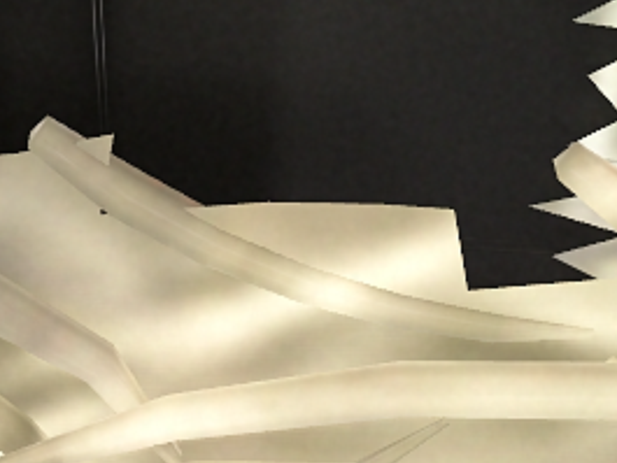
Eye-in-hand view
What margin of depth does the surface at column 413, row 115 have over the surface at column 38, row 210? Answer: 8 centimetres
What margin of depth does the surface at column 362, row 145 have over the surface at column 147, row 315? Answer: 7 centimetres
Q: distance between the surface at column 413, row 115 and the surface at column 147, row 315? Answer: 8 centimetres
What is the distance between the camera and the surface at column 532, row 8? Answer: 16 centimetres
